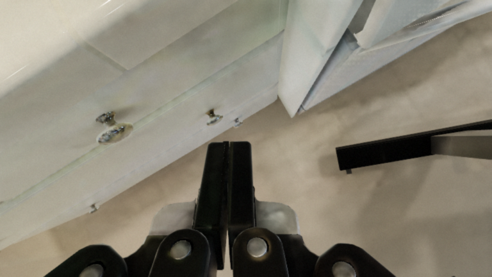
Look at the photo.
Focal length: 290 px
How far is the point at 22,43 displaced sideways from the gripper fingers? Around 0.074 metres to the left.
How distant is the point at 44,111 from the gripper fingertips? About 0.101 metres.
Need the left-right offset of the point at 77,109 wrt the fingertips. Roughly 0.114 metres to the left for the point at 77,109.
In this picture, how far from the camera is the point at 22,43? Around 0.103 metres.
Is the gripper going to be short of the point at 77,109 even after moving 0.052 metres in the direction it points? Yep.
